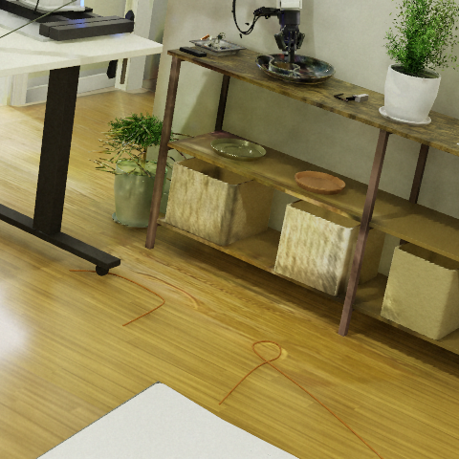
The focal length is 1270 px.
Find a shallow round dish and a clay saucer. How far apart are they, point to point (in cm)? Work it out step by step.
Shallow round dish: at (241, 146), depth ≈ 464.5 cm
Clay saucer: at (316, 179), depth ≈ 444.8 cm
Offset in the image plane ≈ 30.1 cm
Depth offset = 464.5 − 444.8 = 19.7 cm
Straight-line distance = √(offset in the image plane² + depth offset²) = √(30.1² + 19.7²) = 36.0 cm
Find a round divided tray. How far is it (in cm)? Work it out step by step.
Position in the image: (313, 72)
Edge pixels: (256, 63), (333, 74)
Apparent size = √((333 − 256)² + (74 − 63)²) = 78 px
True size ≈ 26.8 cm
Distance = focal length × true size / apparent size = 1270 × 26.8 / 78 = 436.4 cm
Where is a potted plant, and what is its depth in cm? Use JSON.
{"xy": [403, 99], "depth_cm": 404.4}
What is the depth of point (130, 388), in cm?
371.2
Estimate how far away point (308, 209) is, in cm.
446.4
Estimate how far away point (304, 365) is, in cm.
404.4
